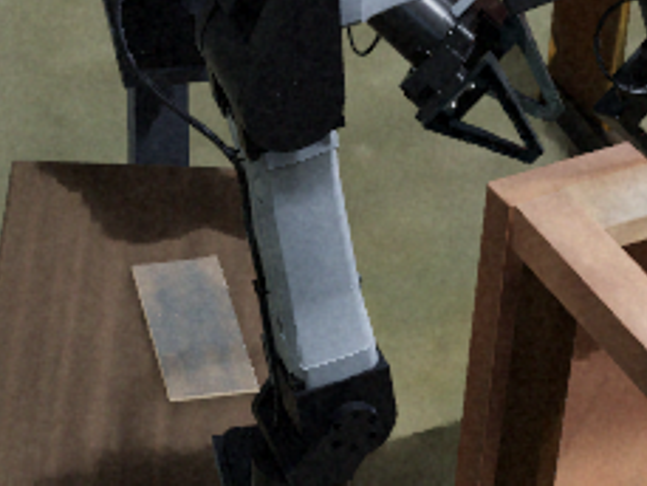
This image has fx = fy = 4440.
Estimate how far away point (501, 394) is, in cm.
320.1
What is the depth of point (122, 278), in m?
3.211
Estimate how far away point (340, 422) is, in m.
2.743
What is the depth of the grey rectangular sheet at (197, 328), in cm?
331.7
